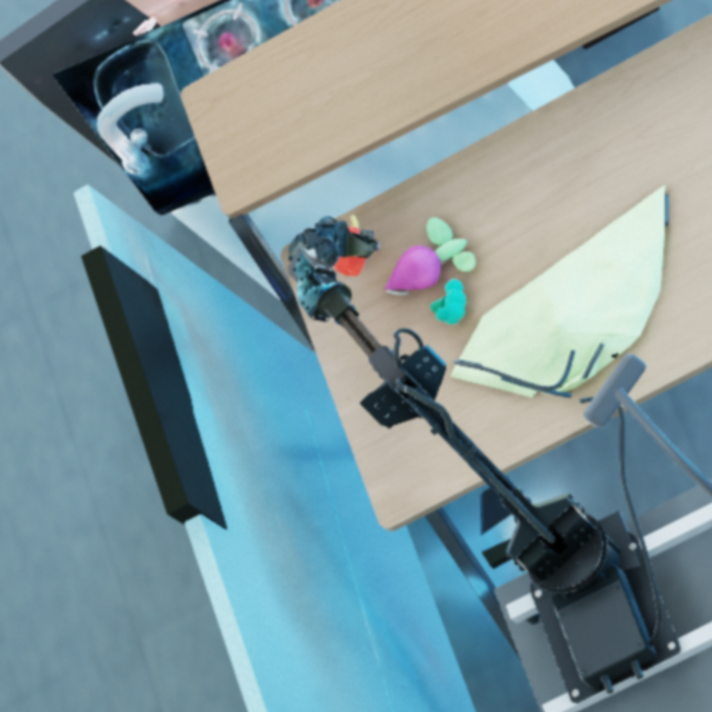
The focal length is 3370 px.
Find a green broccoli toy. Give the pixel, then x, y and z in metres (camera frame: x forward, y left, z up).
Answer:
(445,308), at (4.257, -0.113, 0.061)

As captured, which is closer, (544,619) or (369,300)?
(544,619)

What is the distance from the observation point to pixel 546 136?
431.5 cm

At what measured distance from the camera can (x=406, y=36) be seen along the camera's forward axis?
4329 millimetres

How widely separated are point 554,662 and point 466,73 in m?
0.76

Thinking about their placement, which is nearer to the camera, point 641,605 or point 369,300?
point 641,605

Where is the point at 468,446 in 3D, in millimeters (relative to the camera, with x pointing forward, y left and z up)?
(3958, -132, -107)

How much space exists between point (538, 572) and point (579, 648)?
104 mm

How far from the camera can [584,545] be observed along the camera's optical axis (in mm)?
4003

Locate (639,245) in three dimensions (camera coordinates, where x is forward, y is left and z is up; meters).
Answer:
(4.189, -0.353, 0.138)

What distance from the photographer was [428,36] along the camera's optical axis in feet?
14.16

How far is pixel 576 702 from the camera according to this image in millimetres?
4011

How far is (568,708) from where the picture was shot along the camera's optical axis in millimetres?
4021

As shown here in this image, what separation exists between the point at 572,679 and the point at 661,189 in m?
0.64

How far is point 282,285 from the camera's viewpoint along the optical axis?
4393 millimetres

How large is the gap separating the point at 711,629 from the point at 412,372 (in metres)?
0.47

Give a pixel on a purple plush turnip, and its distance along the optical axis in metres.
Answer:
[419, 272], 4.279 metres

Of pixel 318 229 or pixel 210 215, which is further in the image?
pixel 210 215

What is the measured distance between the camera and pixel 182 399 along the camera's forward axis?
14.205ft
